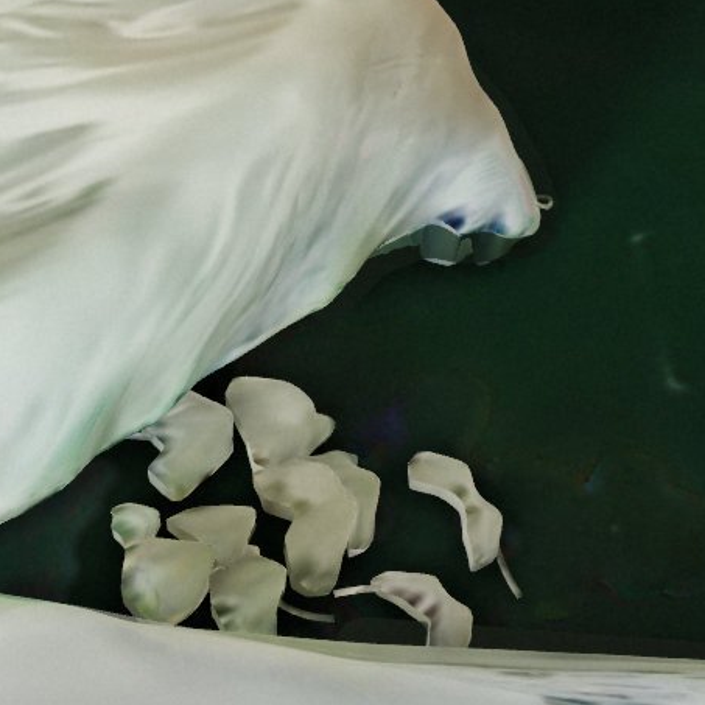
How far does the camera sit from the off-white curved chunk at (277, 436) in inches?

19.0 inches

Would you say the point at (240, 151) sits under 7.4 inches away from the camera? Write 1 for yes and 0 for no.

0

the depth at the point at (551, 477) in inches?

19.6 inches

